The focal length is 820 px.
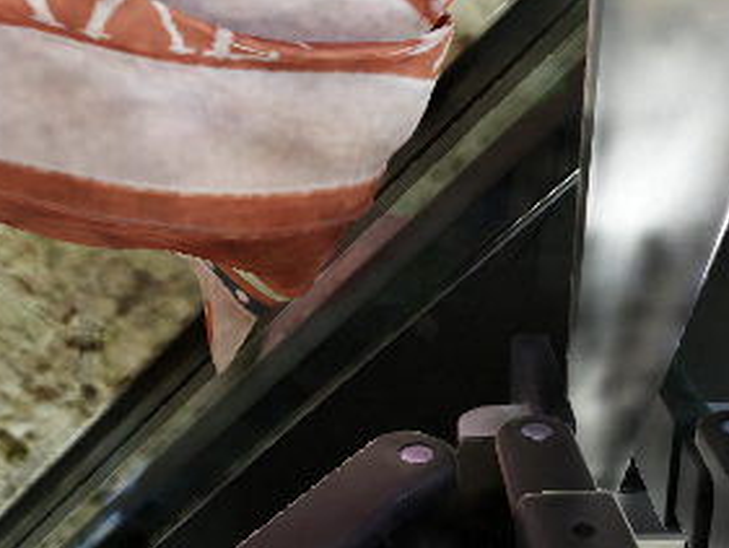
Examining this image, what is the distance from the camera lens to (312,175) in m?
0.180

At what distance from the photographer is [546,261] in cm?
21.0

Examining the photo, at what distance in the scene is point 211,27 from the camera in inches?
5.66

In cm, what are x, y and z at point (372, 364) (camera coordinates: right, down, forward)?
(0.3, 2.5, 23.2)

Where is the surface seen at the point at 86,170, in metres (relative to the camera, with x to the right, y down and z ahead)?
(-0.054, -0.021, 0.168)

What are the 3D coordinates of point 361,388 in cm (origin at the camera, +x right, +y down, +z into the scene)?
(0.0, 3.3, 23.7)

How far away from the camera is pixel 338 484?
0.370 ft

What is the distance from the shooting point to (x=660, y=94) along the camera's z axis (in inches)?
3.55

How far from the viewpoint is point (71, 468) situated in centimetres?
34.0

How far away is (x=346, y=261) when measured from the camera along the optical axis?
219 millimetres

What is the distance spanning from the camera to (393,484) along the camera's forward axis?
0.368 ft

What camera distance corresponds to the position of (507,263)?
211mm
